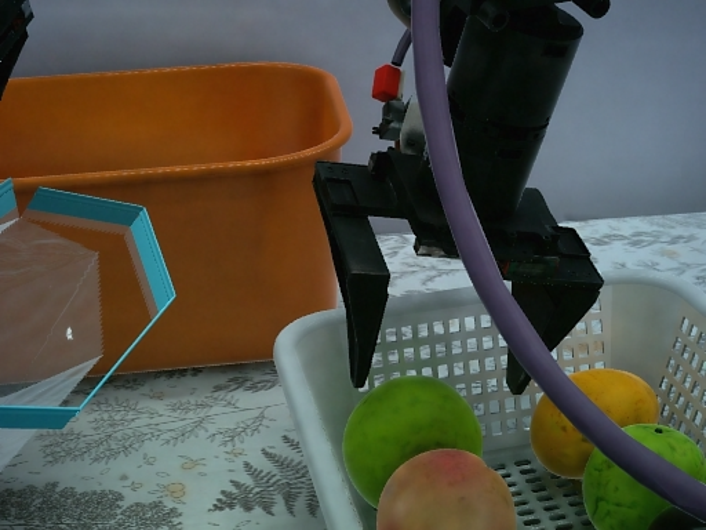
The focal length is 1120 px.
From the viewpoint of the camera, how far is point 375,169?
2.070ft

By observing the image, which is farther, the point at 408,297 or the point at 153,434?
the point at 153,434

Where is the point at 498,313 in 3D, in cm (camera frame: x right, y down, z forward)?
(3.2, 1.1, 24.9)

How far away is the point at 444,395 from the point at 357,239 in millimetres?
111

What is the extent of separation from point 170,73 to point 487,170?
0.492m

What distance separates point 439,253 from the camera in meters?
0.577

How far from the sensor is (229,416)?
30.88 inches

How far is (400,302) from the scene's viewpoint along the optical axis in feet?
2.264

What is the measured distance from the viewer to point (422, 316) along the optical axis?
2.267 ft

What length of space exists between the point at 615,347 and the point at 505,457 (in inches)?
3.94

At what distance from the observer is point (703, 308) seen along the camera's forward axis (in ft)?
2.196

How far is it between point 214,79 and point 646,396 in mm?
501

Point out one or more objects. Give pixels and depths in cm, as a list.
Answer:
- clear zip top bag (58, 334): 65.3 cm

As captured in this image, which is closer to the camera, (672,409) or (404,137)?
(404,137)

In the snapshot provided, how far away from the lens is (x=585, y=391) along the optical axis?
25.91 inches

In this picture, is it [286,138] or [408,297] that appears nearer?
[408,297]

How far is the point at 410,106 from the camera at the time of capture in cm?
66.1

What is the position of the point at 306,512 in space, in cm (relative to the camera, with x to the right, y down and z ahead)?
(-2.8, 15.0, 68.0)
